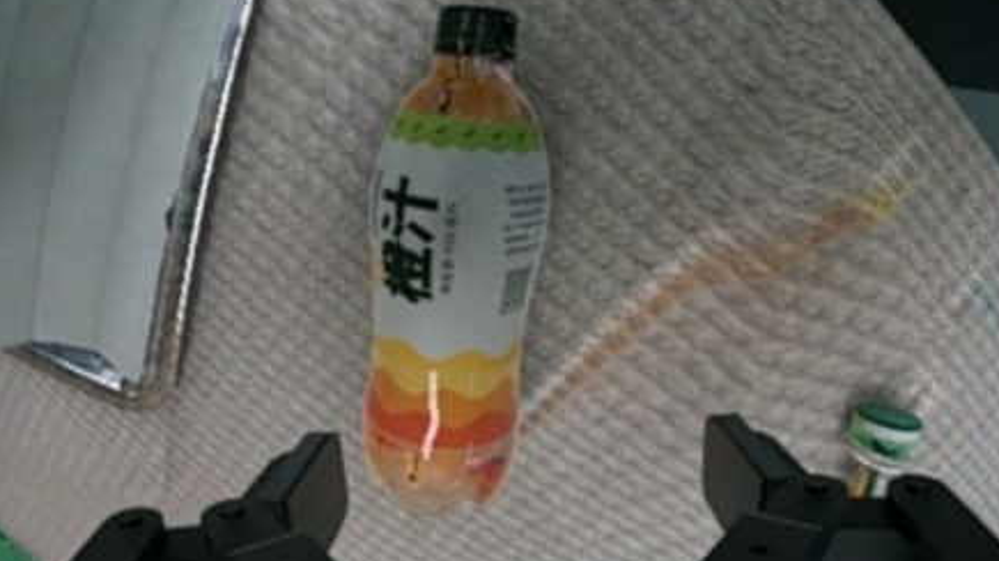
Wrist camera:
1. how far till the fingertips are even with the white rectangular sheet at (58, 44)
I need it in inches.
The approach-axis offset between the TCP and the white rectangular sheet at (58, 44) is 3.5 in.
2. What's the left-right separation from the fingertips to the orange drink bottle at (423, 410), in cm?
To line the gripper up with the orange drink bottle at (423, 410), it needs to move 3.7 cm left.
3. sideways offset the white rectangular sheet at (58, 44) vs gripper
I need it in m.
The side-to-side move that centers the gripper on the white rectangular sheet at (58, 44) is 0.199 m left.
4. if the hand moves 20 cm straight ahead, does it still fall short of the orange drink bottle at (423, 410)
no
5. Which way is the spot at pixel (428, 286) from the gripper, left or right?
Horizontally, the spot at pixel (428, 286) is offset from the gripper to the left.
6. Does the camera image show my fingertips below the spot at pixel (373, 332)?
Yes.
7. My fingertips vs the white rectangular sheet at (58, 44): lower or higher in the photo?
The fingertips are lower in the photo.
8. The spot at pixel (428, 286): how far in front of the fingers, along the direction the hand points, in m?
Along the tool axis, the spot at pixel (428, 286) sits beyond the tool tip by 0.079 m.
